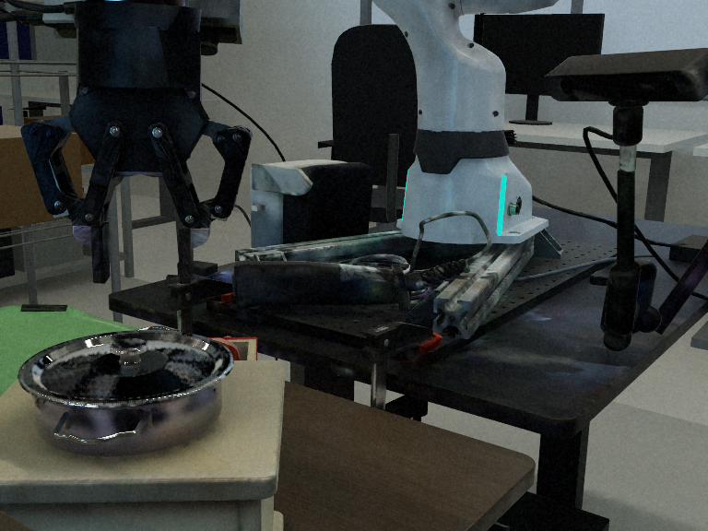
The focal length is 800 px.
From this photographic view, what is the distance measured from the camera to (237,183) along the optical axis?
50.5 centimetres

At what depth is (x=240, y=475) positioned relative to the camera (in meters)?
0.343

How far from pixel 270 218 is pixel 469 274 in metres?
0.311

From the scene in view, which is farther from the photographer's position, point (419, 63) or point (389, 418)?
point (419, 63)

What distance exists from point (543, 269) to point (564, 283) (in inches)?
2.50

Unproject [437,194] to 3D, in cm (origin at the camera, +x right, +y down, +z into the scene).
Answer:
(10.4, -8.9, 100.5)

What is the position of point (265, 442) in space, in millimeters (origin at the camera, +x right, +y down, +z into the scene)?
(-41, 83, 374)

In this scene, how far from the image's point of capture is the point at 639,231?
90.8 centimetres

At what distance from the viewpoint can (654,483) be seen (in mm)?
1986

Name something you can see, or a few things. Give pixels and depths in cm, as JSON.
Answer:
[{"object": "round silver cookware", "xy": [88, 363], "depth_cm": 38.6}, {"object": "long black bar", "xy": [316, 288], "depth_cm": 88.5}]

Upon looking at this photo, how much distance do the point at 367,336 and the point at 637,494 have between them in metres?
1.459

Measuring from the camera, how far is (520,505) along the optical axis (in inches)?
60.37

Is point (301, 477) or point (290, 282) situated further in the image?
point (290, 282)

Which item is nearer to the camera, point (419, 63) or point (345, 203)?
point (419, 63)

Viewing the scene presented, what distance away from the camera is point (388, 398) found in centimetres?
244.6

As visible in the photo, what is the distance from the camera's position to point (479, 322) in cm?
84.9

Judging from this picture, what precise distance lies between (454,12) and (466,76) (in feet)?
0.280

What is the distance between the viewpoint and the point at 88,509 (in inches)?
13.66
